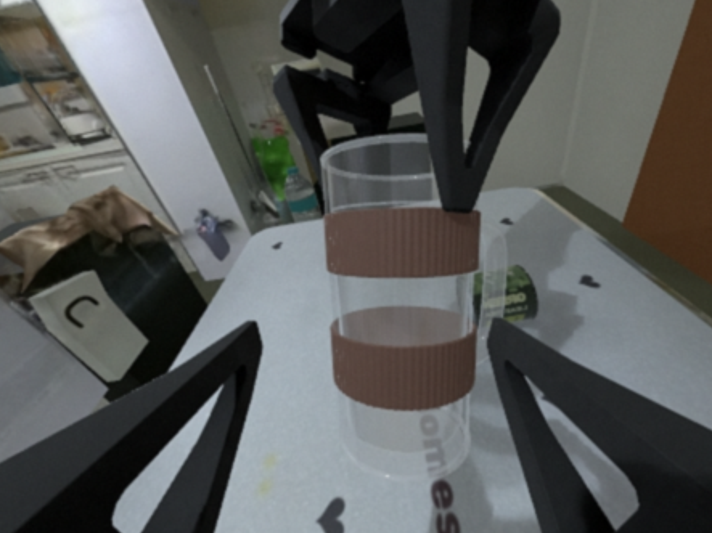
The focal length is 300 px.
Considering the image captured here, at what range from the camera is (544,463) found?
0.08m

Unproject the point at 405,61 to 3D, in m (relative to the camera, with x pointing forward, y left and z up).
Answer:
(0.140, -0.026, 0.101)

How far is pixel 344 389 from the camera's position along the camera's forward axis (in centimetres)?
12.6

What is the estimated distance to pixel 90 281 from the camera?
35.50 inches

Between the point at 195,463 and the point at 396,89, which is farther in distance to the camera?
the point at 396,89

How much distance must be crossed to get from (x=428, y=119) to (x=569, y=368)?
0.263ft

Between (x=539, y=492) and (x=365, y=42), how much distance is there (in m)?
0.20

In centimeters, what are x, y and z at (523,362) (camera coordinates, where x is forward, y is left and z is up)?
(8.5, -5.0, -2.8)

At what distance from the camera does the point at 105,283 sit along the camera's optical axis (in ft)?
3.27

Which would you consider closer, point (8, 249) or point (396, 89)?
point (396, 89)

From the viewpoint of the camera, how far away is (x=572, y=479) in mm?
80

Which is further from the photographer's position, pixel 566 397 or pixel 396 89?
pixel 396 89

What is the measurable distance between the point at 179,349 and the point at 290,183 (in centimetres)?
93.2

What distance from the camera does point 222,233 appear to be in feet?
6.14

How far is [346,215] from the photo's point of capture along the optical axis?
111 millimetres

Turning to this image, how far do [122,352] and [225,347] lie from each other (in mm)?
1113

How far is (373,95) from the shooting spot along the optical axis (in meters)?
0.17
